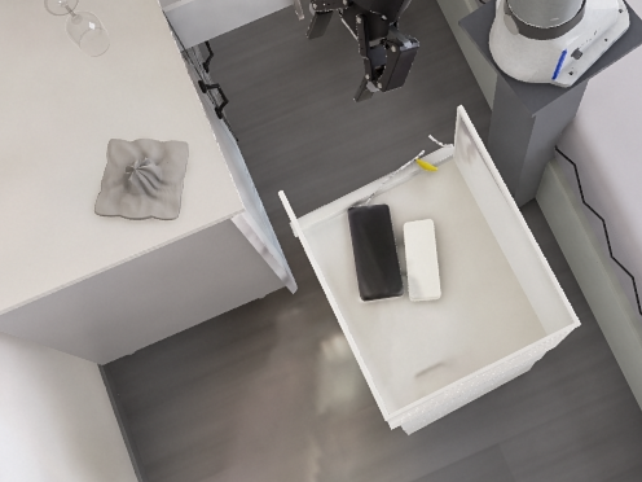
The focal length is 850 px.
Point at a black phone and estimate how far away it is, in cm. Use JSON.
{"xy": [377, 227], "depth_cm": 154.4}
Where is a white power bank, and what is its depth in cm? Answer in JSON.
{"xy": [418, 254], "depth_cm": 151.4}
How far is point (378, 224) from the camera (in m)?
1.545
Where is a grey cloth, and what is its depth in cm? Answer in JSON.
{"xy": [152, 174], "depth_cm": 132.7}
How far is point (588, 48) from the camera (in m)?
1.329
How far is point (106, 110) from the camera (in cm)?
137.8
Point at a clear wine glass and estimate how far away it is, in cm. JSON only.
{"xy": [84, 34], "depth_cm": 134.0}
